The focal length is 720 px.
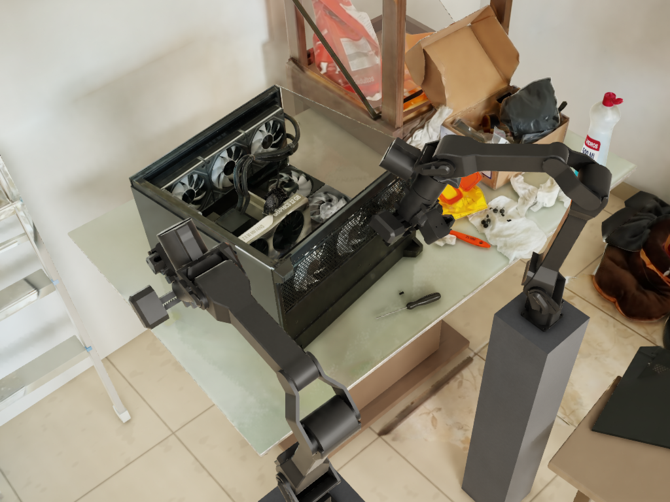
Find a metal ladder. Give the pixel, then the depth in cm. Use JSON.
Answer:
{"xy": [13, 391], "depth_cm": 197.6}

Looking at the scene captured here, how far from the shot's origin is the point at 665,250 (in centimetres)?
260.9

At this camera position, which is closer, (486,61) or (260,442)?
(260,442)

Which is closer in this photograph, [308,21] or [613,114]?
[613,114]

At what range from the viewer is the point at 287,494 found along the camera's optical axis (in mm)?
1157

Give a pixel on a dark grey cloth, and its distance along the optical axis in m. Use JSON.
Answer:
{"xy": [623, 226], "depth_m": 2.608}

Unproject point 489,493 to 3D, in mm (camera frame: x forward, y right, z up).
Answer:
(1973, 424, -667)

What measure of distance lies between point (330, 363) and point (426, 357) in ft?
3.311

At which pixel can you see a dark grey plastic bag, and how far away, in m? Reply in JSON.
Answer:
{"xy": [519, 110], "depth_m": 1.793}

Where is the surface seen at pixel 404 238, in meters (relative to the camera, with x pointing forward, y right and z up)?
(1.604, 0.156, 0.029)

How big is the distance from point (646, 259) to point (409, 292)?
1.339m

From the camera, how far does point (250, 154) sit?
155.1 cm

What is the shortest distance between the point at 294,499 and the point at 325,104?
116.3 cm

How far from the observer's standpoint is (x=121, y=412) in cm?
227.2

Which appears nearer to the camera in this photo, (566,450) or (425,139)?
(566,450)

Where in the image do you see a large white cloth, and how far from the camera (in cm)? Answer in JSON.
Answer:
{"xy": [519, 236], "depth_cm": 166.0}

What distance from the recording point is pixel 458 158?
1.257 m

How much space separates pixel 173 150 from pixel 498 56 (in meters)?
0.911

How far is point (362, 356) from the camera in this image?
1.452m

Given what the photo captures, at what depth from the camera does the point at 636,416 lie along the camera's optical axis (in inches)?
68.33

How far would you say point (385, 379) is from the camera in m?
2.265
